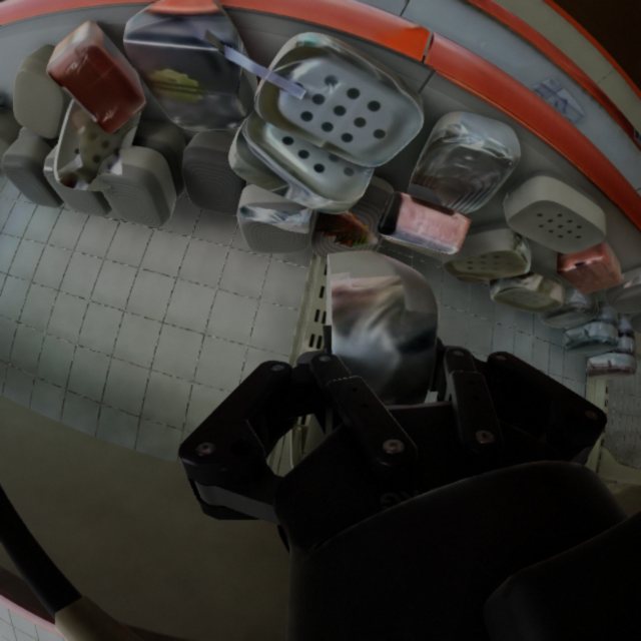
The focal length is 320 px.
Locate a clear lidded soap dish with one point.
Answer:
(447,171)

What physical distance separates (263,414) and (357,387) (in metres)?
0.032

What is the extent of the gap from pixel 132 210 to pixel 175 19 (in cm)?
25.5

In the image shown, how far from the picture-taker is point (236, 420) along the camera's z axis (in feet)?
0.291

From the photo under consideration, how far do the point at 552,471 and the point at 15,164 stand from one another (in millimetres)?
523

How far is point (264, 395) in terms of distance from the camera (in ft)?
0.338

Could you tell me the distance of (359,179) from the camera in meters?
0.279

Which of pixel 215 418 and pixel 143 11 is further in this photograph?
pixel 143 11

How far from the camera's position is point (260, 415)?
101 millimetres

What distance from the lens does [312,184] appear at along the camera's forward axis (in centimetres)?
26.7

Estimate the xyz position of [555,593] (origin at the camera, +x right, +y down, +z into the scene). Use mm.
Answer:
(21, 25, 16)

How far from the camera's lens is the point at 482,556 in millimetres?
28

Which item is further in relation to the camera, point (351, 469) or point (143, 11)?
point (143, 11)

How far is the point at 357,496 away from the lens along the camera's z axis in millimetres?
66

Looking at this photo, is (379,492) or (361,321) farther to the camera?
(361,321)

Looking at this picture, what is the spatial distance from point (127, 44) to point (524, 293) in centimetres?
60.0

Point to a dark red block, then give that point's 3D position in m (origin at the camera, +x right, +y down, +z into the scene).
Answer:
(103, 74), at (-0.171, -0.194, 0.159)

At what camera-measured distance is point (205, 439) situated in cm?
8.0

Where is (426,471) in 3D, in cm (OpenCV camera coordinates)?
(2.7, 3.8, 7.2)
